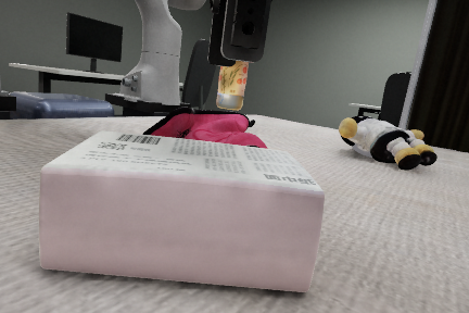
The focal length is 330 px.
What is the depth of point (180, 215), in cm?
15.8
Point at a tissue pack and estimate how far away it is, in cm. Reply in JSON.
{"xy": [88, 221], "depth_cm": 15.7}
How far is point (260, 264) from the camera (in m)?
0.165
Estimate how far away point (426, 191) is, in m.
0.416
